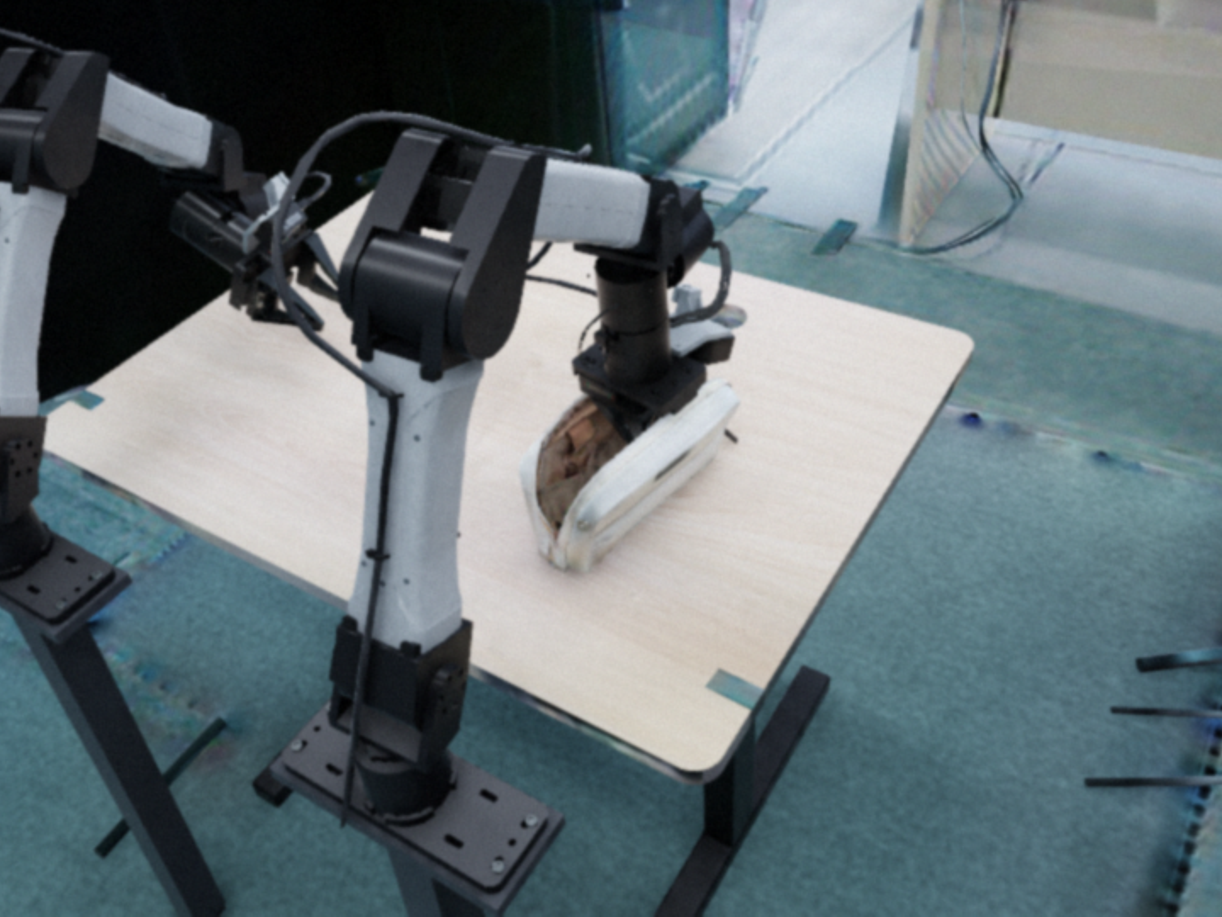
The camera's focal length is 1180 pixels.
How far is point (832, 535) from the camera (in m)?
1.02
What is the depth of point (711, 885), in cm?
139.5
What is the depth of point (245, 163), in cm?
242.2
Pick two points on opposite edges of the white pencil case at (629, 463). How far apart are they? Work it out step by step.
Physical size: about 12.5 cm
Edge pixels: (573, 400), (663, 502)
Size in pixels = sqrt((663 - 573)^2 + (502 - 400)^2) = 136 px
